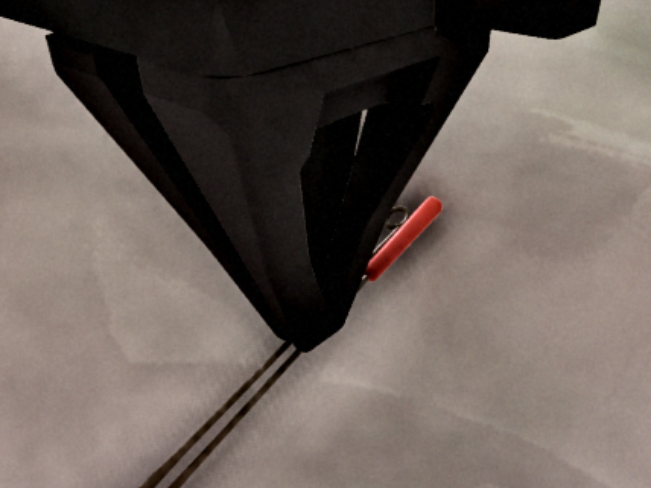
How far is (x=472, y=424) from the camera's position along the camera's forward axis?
157mm

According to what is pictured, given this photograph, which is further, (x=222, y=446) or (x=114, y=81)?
(x=222, y=446)

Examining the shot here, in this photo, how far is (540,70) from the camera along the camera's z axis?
0.170m

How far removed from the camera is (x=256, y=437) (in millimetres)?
157

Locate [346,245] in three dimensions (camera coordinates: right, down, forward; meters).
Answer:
(0.005, 0.001, 0.134)

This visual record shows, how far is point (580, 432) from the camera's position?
14.5 centimetres

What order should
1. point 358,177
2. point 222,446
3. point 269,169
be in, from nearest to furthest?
point 269,169, point 358,177, point 222,446

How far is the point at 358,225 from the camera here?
0.430 feet

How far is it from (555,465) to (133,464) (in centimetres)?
11.0

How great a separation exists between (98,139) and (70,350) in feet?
0.188

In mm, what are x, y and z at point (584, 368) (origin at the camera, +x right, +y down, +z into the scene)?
(71, 34, 150)

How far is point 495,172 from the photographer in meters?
0.168

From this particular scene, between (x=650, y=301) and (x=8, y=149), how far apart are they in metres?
0.170

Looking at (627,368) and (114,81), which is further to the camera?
(627,368)

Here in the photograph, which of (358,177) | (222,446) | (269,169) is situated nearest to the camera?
(269,169)

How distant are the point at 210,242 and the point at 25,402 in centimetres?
6.7

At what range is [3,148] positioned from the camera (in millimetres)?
156

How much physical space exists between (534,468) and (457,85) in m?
0.100

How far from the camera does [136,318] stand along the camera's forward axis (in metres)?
0.164

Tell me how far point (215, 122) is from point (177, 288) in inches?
3.87

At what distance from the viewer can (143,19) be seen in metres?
0.083

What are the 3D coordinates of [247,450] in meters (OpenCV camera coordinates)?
(-0.021, 0.056, 0.154)

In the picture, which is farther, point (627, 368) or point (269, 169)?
point (627, 368)
